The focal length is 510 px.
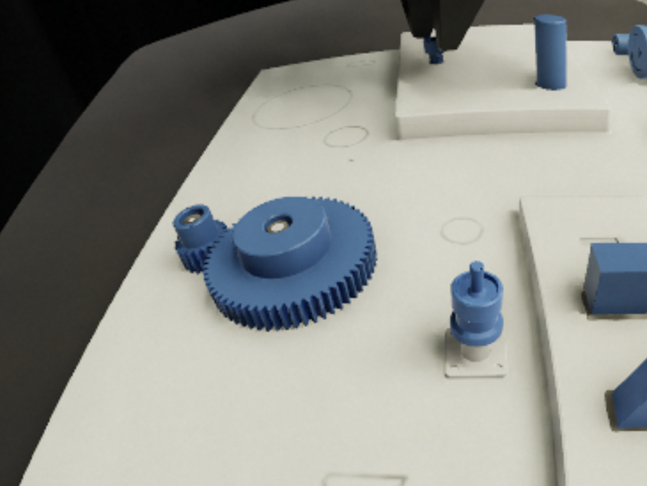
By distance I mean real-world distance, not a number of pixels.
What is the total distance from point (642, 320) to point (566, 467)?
0.053 m

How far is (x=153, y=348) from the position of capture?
0.552ft

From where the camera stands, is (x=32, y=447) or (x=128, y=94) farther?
(x=128, y=94)

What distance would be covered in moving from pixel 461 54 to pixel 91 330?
256mm

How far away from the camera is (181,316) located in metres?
0.178

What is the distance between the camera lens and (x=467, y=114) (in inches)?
8.98

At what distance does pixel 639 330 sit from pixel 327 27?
0.439m

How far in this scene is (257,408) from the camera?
0.139 metres

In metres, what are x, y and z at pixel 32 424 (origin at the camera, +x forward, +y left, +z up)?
(0.159, 0.109, -0.065)

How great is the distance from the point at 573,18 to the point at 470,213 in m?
0.328

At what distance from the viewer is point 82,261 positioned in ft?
0.784

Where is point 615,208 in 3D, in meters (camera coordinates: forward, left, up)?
(0.162, -0.104, 0.016)

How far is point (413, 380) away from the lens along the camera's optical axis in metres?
0.136

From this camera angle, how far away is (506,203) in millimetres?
190

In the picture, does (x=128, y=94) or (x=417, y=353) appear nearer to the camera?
(x=417, y=353)

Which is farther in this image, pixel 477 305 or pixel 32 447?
pixel 32 447

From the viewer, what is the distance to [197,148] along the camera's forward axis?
310 millimetres
